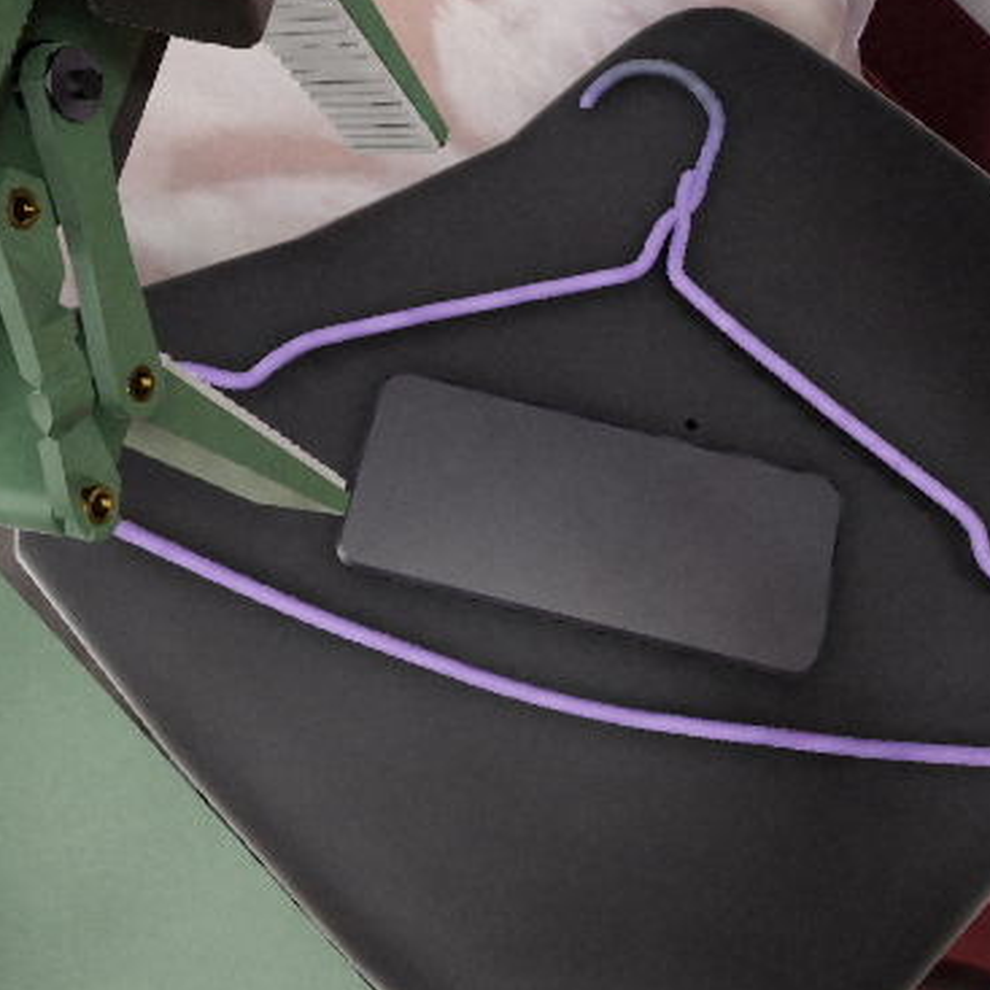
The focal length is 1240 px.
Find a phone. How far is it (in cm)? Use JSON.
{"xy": [632, 492], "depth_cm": 41.4}
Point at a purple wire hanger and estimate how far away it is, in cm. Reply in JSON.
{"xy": [683, 284], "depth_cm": 43.1}
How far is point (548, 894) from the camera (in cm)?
38.5
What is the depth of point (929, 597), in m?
0.423
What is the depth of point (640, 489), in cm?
41.4
